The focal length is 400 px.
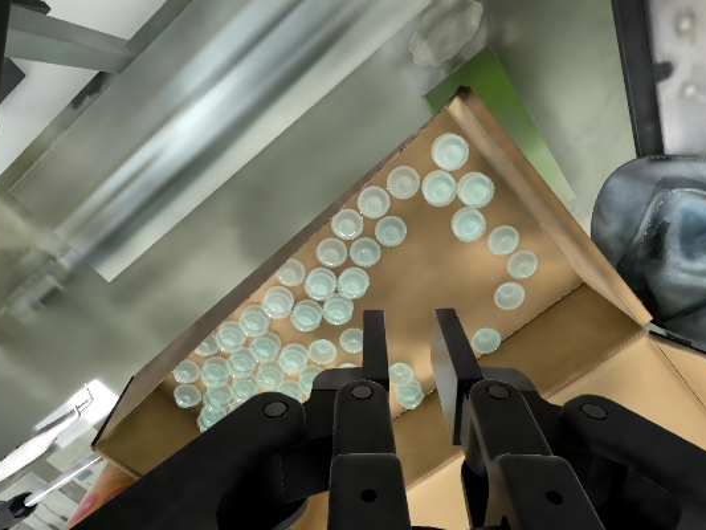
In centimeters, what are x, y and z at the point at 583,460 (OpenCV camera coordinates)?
(4.7, 3.9, 8.0)

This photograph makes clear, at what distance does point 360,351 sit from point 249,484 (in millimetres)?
108

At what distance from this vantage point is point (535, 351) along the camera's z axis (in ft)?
0.570

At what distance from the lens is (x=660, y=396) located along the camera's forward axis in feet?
0.500

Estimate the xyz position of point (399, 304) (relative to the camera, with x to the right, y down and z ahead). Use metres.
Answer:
(0.022, 0.018, 0.187)

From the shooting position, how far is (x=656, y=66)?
0.149 meters

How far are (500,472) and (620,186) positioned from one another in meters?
0.144

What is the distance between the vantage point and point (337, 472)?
6.5cm

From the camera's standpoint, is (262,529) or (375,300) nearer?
(262,529)

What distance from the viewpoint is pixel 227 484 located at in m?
0.072

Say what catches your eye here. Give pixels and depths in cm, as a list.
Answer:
- small translucent cup [517,265]: 17.4 cm

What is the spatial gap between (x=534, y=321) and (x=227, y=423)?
0.500ft

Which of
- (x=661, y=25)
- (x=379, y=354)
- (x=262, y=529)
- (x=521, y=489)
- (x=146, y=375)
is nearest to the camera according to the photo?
(x=521, y=489)

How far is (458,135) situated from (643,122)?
72 mm

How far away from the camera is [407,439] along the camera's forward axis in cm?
19.4

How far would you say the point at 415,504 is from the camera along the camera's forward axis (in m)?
0.177

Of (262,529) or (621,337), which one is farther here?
(621,337)

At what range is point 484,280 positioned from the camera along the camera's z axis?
182mm
